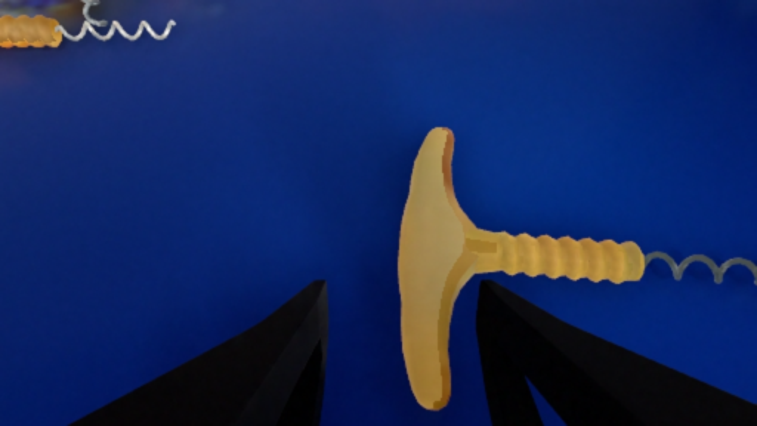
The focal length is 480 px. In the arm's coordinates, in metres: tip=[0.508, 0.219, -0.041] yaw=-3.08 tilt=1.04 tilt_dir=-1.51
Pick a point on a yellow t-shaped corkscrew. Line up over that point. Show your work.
Yellow t-shaped corkscrew: at (423, 252)
Going straight down, the gripper lands at: (402, 306)
Error right in the image: about 0.006 m
Error up in the image: about 0.013 m
Image right, in the arm's axes = (cos(yaw), sin(yaw)) = (cos(-3.08), sin(-3.08)) = (-0.998, -0.062)
Image up, in the arm's axes = (-sin(yaw), cos(yaw)) = (0.062, -0.998)
Move = error right * image right + error up * image up = 0.006 * (-0.998, -0.062) + 0.013 * (0.062, -0.998) = (-0.005, -0.013) m
Target = tip + move = (0.508, 0.219) + (-0.005, -0.013) = (0.503, 0.206) m
Distance to move = sqrt((-0.005)^2 + (-0.013)^2) = 0.014 m
Lined up to begin with (within 0.02 m)? 0.014 < 0.02, so yes
